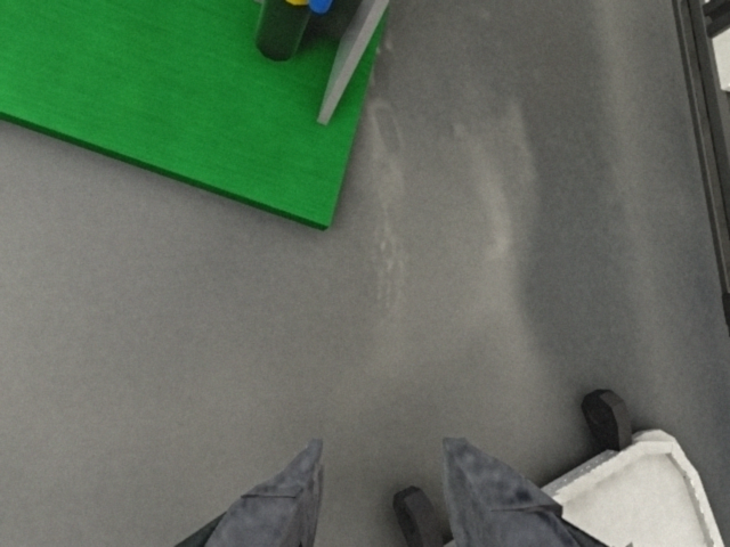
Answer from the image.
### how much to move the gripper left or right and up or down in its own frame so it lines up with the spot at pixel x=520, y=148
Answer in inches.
right by 3 in; up by 1 in

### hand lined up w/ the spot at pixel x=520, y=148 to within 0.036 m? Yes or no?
no

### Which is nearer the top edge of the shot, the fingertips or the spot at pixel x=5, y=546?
the fingertips

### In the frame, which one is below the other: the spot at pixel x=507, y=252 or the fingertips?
the fingertips

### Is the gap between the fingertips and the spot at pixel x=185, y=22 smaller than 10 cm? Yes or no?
no

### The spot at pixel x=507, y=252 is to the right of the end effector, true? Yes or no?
yes

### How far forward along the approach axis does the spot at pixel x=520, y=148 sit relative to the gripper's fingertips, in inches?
7 in

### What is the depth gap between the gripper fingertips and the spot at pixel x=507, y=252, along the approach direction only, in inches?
6 in

